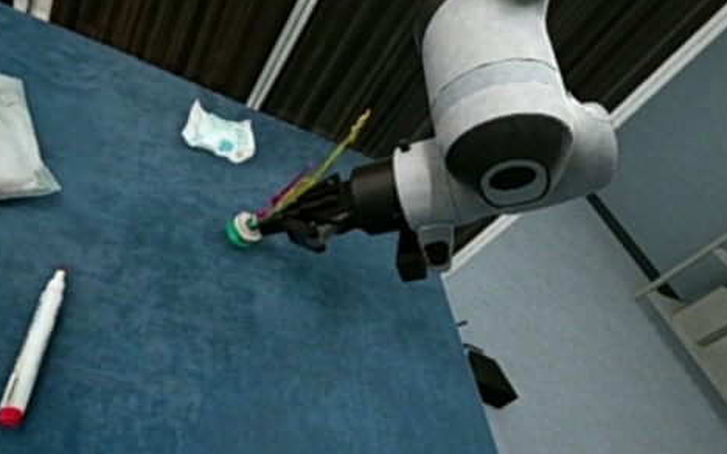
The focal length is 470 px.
Between pixel (17, 373) and pixel (174, 16), the one closer to the camera is pixel (17, 373).
Pixel (538, 20) is at a depth of 0.365 m.
When pixel (235, 157) and pixel (524, 45) are compared by distance to the camera, the closer is pixel (524, 45).
The depth of pixel (488, 58) is 0.340 m.
From the viewpoint of this photo, pixel (177, 31) is 0.886 m away.
As the crow flies, pixel (17, 373) to pixel (488, 58) is 0.402 m.
